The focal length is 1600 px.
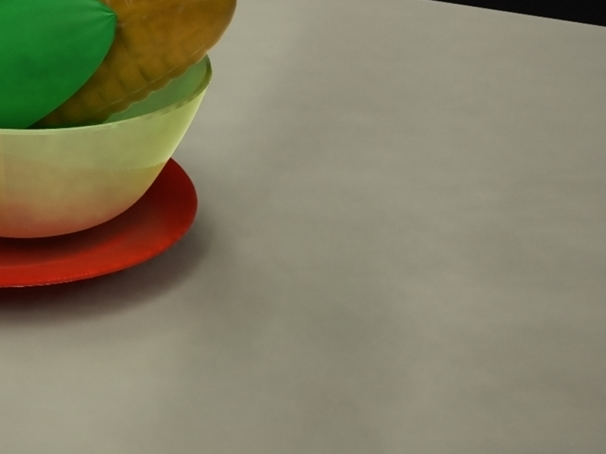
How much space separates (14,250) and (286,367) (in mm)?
67

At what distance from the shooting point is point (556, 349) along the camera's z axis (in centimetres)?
34.1

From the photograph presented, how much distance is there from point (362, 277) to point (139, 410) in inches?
3.20

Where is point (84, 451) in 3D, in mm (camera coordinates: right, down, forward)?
(-39, 40, 282)

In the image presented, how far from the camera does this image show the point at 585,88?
0.508 m

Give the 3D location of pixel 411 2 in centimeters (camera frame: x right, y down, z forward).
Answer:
(3.9, -8.0, 57.4)

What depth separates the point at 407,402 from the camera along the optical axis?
31.2cm

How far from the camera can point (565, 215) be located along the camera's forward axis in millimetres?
410

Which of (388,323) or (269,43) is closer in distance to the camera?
(388,323)

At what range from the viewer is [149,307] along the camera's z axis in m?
0.335

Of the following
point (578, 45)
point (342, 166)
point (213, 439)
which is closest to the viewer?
point (213, 439)

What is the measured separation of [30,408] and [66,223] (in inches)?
2.14

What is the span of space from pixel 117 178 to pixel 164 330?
3.3 cm

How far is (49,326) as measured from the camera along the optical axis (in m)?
0.322

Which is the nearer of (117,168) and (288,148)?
(117,168)

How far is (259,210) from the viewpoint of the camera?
0.388 metres

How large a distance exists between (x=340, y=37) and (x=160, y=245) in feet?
0.666

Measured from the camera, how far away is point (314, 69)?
491 mm

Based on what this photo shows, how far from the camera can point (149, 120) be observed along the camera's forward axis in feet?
1.058

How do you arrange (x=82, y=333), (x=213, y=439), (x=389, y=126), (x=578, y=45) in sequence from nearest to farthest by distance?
1. (x=213, y=439)
2. (x=82, y=333)
3. (x=389, y=126)
4. (x=578, y=45)

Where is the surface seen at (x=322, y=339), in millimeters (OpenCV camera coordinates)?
(4, 23, 332)

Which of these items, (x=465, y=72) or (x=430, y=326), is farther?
(x=465, y=72)
